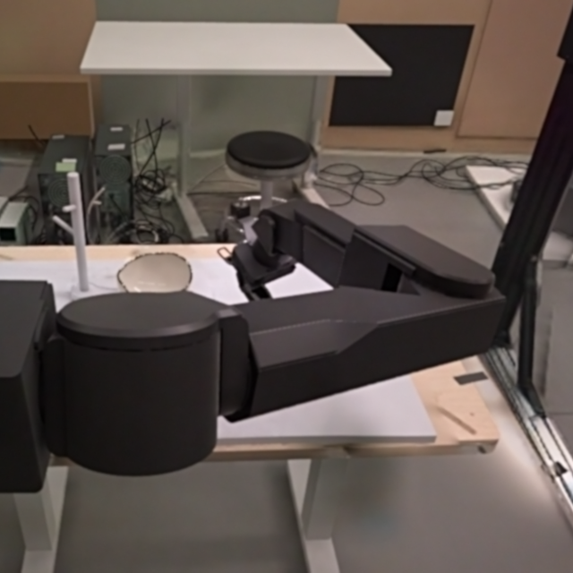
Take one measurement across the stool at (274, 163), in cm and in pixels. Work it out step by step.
True span ≈ 28.7 cm
Opposite edges: (240, 175), (310, 151)
Span in pixels = sqrt((310 - 240)^2 + (175 - 151)^2) = 74 px
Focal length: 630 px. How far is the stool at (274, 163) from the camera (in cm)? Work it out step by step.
Distance from the camera = focal length * true span / span in pixels = 630 * 28.7 / 74 = 244.3 cm
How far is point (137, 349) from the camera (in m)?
0.42
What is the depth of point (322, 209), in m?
0.86
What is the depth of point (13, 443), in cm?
43.3
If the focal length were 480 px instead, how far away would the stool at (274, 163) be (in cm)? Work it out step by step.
Distance from the camera = focal length * true span / span in pixels = 480 * 28.7 / 74 = 186.2 cm
